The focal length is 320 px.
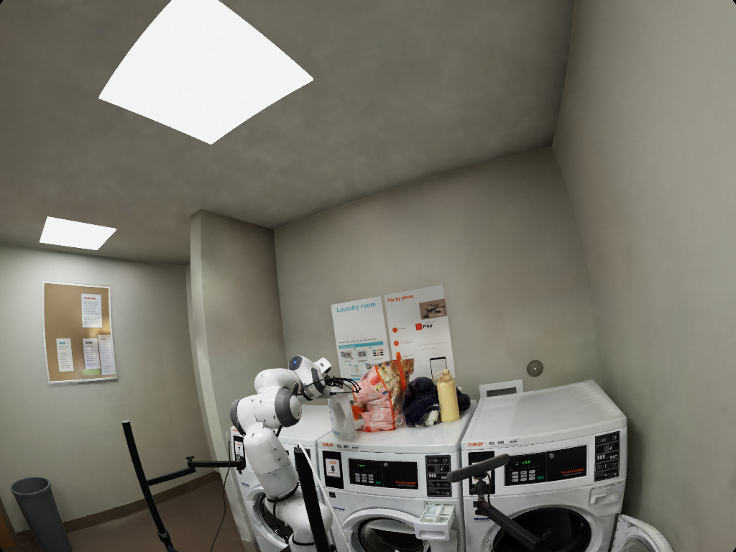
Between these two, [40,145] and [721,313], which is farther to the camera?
[40,145]

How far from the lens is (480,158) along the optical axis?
1836 millimetres

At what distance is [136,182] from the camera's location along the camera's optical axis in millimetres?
1397

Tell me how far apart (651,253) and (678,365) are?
0.379 meters

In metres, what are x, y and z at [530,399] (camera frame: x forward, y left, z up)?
(1.405, -0.848, -0.646)

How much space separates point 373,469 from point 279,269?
181.2 cm

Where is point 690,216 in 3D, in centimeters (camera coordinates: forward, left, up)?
(48.7, -81.4, 15.0)

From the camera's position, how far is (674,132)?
0.454m

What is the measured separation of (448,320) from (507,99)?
4.359 feet

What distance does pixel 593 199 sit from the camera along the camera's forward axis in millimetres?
1226

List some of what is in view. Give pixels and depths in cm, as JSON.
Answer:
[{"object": "yellow water bottle", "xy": [450, 398], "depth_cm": 139.8}, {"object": "white laundry detergent jug", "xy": [342, 418], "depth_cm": 138.3}]

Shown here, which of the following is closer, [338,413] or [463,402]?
[338,413]

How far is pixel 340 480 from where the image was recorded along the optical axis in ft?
4.167

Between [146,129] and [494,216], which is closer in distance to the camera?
[146,129]

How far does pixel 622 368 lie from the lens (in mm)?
1110

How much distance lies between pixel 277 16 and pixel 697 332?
1504 mm

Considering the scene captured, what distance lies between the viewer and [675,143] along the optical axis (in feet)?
1.522

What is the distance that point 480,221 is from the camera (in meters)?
1.886
